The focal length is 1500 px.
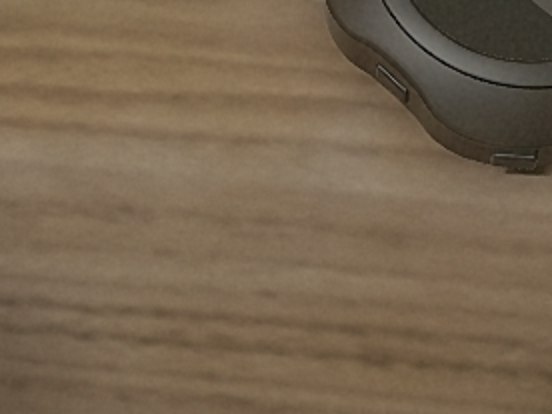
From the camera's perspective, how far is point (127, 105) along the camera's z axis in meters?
0.274

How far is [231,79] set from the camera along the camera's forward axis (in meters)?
0.273

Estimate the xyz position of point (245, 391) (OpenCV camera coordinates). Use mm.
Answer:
(-5, 31, 254)

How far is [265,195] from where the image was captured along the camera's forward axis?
265mm

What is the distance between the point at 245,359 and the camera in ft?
0.841

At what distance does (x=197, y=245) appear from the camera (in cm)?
26.4

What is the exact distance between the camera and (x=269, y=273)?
26.0 centimetres

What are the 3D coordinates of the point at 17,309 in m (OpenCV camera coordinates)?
(-0.045, 0.018, 0.264)

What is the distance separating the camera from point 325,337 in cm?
25.6

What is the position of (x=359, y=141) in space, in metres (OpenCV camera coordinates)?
(0.015, -0.012, 0.266)

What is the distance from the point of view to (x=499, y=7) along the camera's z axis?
0.822 feet

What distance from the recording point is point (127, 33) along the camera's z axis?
0.278 m

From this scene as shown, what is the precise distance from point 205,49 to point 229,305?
4.9 centimetres

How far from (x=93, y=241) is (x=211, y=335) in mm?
28
